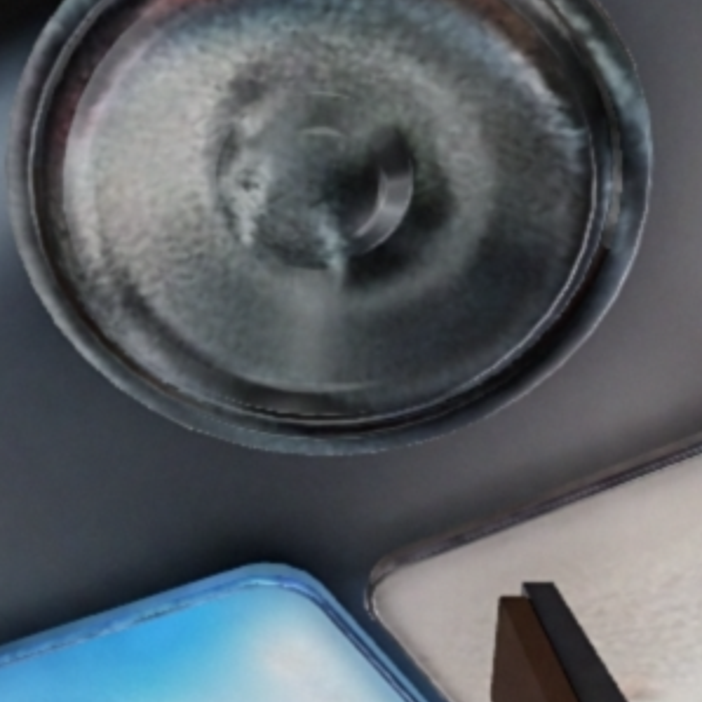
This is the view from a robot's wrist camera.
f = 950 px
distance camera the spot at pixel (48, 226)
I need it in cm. 8.4
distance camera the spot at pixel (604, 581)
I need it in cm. 14.6
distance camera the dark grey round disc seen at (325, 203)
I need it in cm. 8.6
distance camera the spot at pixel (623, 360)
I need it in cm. 12.9
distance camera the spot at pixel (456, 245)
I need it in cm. 9.0
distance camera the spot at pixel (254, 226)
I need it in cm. 8.9
